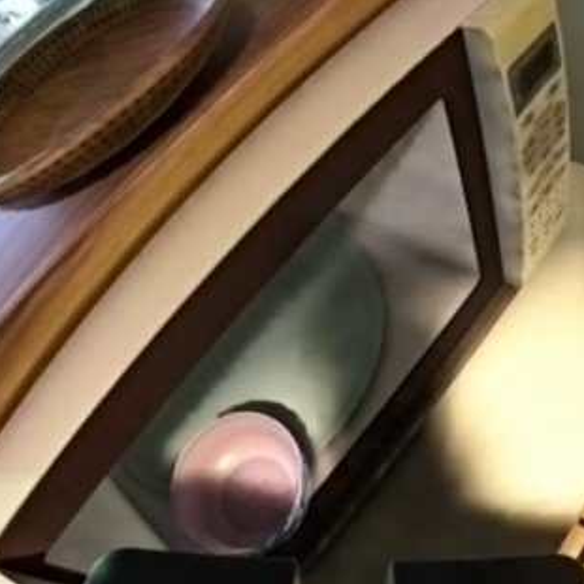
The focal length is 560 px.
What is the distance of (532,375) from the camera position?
48.5 cm

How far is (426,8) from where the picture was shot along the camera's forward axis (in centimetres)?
34.4

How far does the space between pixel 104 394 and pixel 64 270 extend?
0.062m

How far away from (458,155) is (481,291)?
16.3 cm

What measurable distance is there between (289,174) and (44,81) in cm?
29.0

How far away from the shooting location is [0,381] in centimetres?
25.2

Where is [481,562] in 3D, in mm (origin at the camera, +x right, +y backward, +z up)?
(17, -46, -25)

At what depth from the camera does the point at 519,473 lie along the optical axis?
1.440 feet

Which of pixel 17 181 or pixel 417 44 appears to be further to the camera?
pixel 417 44

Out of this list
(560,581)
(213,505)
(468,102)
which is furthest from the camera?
(213,505)

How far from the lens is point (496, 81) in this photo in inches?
13.18

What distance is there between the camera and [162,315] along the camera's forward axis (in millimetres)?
266

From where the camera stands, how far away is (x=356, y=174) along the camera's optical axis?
0.312m

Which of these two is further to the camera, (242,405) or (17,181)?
(242,405)

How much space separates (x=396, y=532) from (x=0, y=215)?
0.417 m

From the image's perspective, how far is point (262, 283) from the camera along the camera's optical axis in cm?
29.7

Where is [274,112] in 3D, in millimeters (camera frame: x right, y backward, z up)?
(-12, -329, 108)
